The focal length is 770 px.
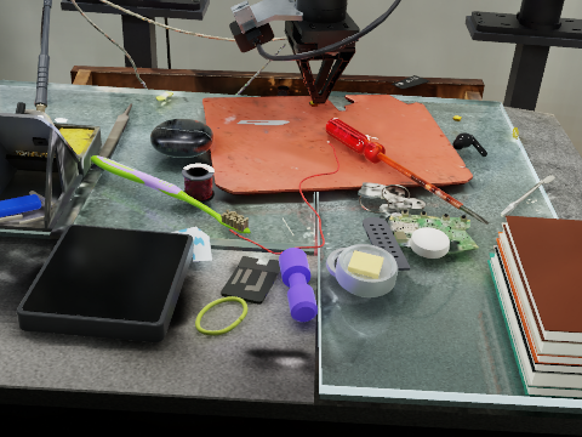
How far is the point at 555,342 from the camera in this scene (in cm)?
52.1

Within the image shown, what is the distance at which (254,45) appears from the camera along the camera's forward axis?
0.837 m

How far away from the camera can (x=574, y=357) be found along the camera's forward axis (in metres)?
0.528

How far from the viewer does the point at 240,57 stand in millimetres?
1949

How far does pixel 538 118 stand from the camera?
0.989m

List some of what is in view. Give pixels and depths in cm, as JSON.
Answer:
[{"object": "red screwdriver", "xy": [354, 135], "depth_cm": 82.4}, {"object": "notebook", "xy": [532, 378], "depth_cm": 54.1}, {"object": "soldering iron stand", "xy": [38, 164], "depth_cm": 74.4}, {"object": "black square slab", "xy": [153, 264], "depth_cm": 64.8}]

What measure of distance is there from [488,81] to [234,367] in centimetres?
154.7

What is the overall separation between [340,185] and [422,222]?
3.78 inches

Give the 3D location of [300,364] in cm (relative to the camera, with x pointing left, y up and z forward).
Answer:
(-0.7, -11.0, 58.3)

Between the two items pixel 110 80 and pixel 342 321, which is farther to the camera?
pixel 110 80

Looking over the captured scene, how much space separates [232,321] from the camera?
621 mm

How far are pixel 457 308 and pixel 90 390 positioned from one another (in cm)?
29.8

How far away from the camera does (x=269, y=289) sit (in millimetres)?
655

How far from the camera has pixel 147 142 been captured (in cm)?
85.7

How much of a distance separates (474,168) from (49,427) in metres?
0.510

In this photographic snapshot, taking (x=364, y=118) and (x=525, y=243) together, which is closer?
(x=525, y=243)

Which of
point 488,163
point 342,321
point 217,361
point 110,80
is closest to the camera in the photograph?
point 217,361

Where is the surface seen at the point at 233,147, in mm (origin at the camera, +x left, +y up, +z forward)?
(61, 76, 828)
